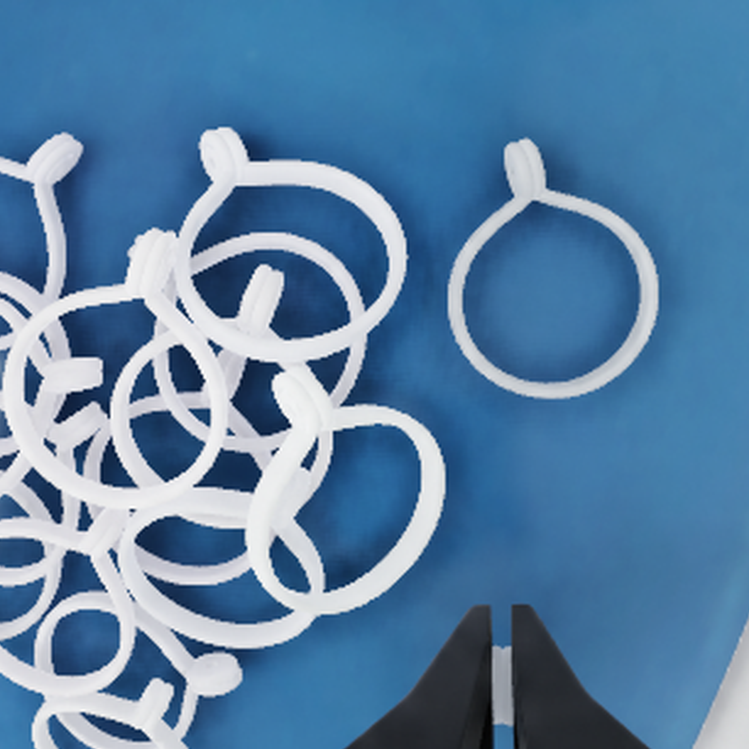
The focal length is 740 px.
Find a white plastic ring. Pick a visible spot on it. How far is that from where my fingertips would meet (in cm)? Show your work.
Where the fingertips would meet: pixel (502, 633), depth ≈ 11.6 cm
White plastic ring: pixel (515, 162), depth ≈ 13.6 cm
Forward = object depth - fingertip depth = 13.6 - 11.6 = 2.0 cm
Right of the fingertips ≈ 0.3 cm
Down from the fingertips ≈ -8.7 cm
Straight-line distance = √(forward² + right² + down²) = √(2.0² + 0.3² + (-8.7)²) = 8.9 cm
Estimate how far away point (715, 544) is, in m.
0.18
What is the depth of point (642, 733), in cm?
18.8
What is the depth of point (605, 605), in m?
0.18
